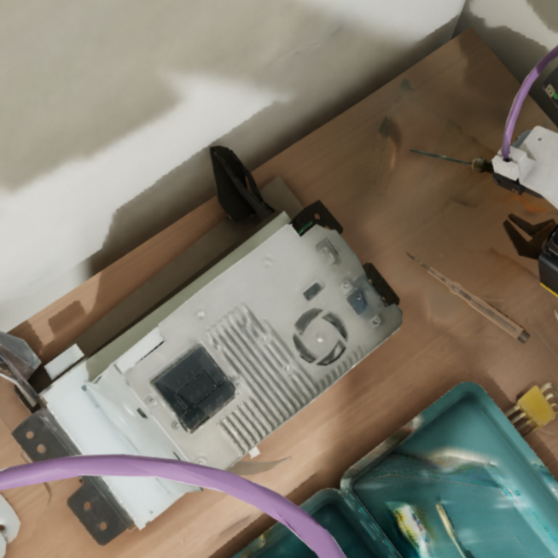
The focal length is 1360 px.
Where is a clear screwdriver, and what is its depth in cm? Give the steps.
Pixel: (487, 307)
Endpoints: (411, 254), (527, 338)
Span in the image = √((527 − 411)² + (338 − 254)²) = 143 px
True span ≈ 12.3 cm
Depth = focal length × true span / span in the image = 1360 × 12.3 / 143 = 117.0 cm
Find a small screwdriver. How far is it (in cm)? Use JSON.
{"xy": [483, 167], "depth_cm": 120.7}
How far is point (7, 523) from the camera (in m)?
1.052
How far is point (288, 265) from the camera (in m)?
0.952
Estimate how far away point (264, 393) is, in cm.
92.9
